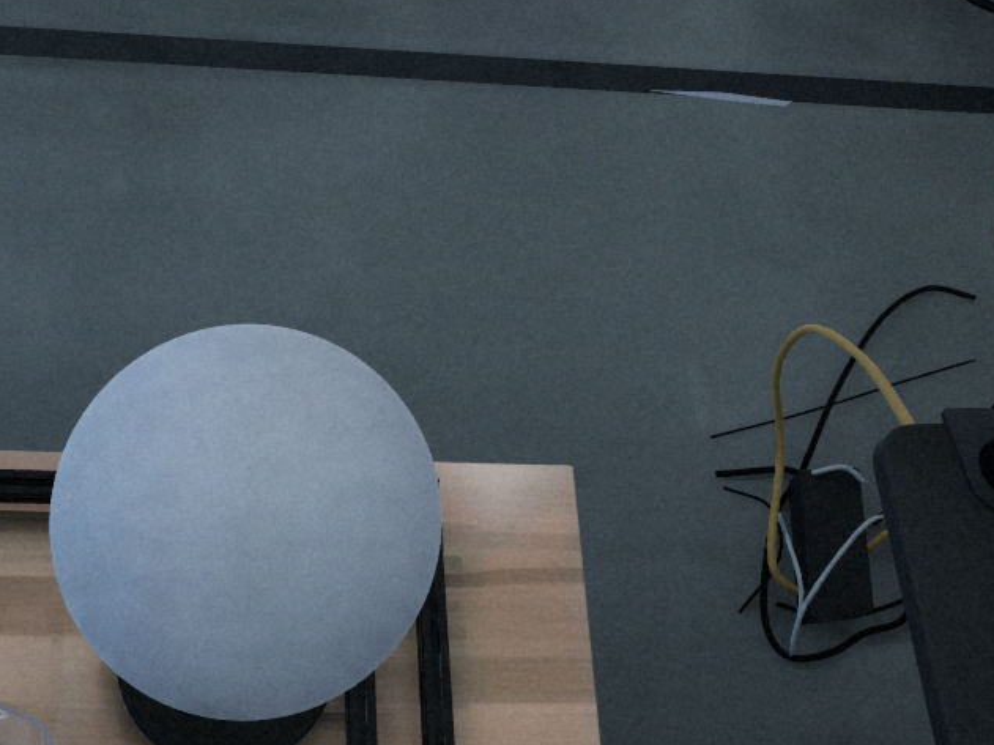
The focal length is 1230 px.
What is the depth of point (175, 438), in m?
0.536
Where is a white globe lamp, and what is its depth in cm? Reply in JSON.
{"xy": [244, 589], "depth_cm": 52.1}
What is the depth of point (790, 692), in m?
1.694
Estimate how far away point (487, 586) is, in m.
0.935
